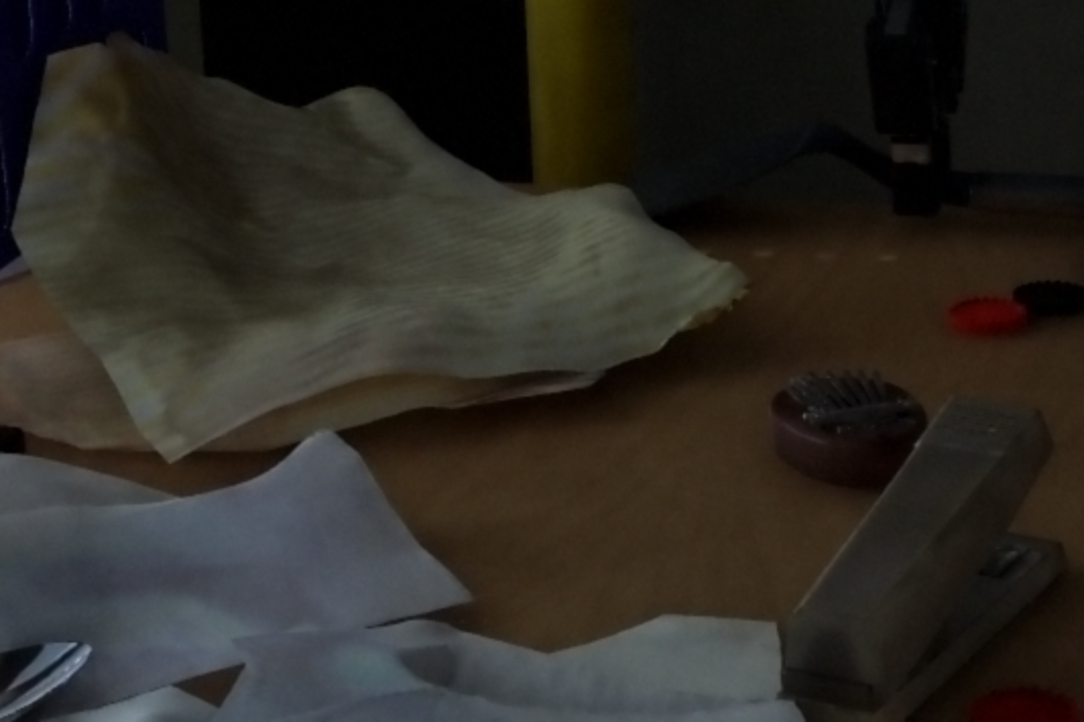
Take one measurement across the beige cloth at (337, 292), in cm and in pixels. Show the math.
Physical size ≈ 24.5 cm
Endpoints: (13, 219), (629, 359)
Size in pixels = √((629 - 13)² + (359 - 219)²) = 632 px
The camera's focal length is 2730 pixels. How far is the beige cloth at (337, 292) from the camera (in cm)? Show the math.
Distance = focal length · physical size / size in pixels = 2730 · 24.5 / 632 = 105.8 cm
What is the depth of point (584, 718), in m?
0.745
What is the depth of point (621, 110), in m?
1.658
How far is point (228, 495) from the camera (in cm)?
86.2
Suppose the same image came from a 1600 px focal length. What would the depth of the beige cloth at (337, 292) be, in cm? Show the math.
Distance = focal length · physical size / size in pixels = 1600 · 24.5 / 632 = 62.0 cm
